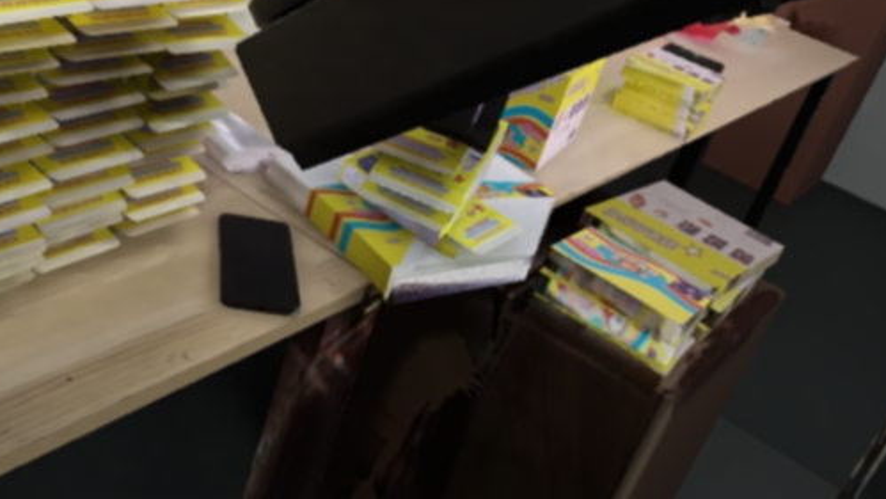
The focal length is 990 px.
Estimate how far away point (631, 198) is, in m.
1.61
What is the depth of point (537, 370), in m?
1.40
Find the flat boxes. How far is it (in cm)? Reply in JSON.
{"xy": [677, 306], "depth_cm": 130.0}
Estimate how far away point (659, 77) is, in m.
1.73
